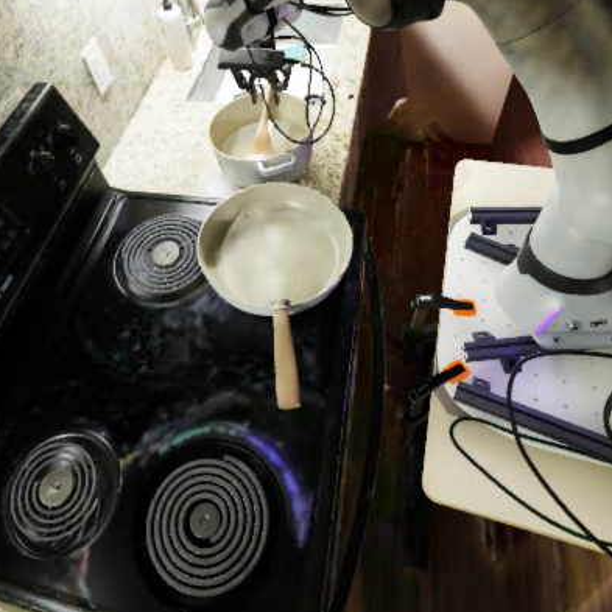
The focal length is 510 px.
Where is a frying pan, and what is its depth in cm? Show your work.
Pixel: (243, 257)
Edges: (199, 265), (315, 305)
Span in the image = √((315 − 199)² + (305 − 265)²) = 123 px
Actual span ≈ 21.9 cm
Distance = focal length × actual span / span in the image = 510 × 21.9 / 123 = 90.8 cm
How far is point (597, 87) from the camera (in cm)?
49.5
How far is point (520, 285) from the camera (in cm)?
77.5
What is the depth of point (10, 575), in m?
0.718
